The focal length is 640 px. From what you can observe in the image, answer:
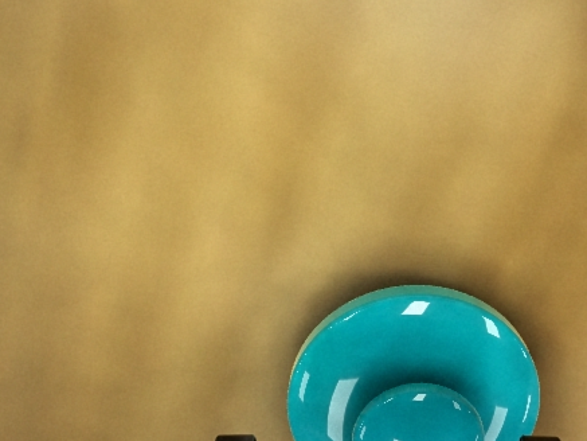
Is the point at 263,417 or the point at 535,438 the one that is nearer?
the point at 535,438

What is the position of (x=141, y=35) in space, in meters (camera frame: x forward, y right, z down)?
(0.126, -0.029, -0.035)

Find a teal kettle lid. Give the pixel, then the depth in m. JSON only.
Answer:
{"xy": [418, 426], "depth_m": 0.123}

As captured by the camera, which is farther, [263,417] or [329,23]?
[263,417]

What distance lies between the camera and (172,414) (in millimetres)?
157

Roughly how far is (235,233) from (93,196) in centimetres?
3.1

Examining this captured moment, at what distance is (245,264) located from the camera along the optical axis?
0.462ft

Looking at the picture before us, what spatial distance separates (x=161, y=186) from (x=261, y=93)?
0.029 metres

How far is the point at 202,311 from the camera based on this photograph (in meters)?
0.146

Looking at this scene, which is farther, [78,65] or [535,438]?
[78,65]

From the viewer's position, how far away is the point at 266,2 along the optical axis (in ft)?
0.398

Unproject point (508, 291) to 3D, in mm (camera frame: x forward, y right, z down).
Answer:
(138, 48, 16)

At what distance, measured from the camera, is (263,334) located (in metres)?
0.147

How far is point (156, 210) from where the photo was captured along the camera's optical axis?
0.138 meters

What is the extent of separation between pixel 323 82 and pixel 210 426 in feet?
0.288

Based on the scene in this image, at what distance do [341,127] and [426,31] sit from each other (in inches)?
0.97

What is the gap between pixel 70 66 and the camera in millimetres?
129

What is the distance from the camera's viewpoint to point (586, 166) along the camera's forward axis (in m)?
0.126
